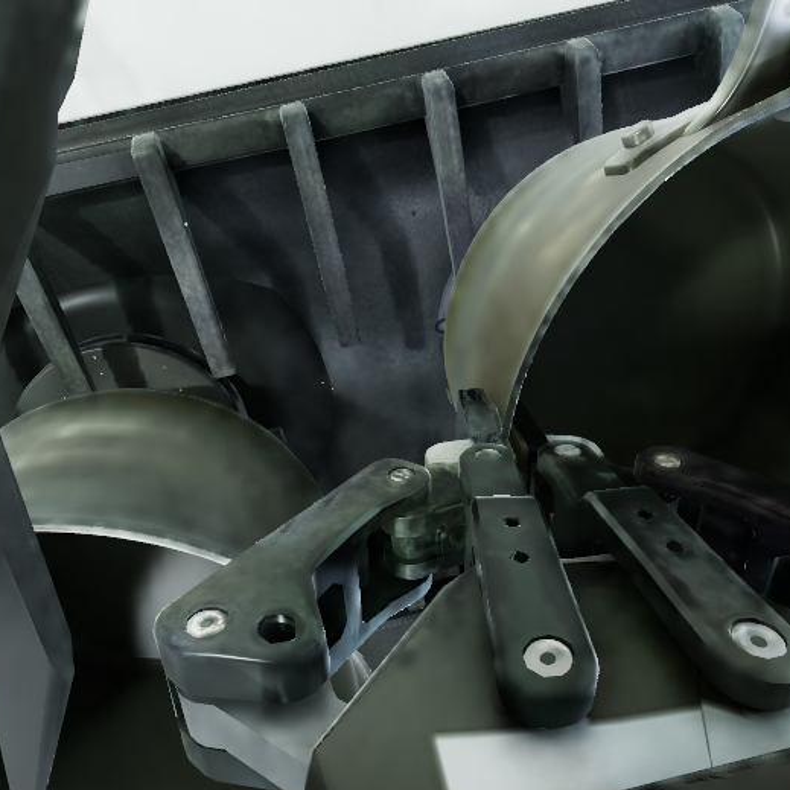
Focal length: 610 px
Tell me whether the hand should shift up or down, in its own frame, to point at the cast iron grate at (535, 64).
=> up
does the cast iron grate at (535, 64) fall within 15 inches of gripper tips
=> yes
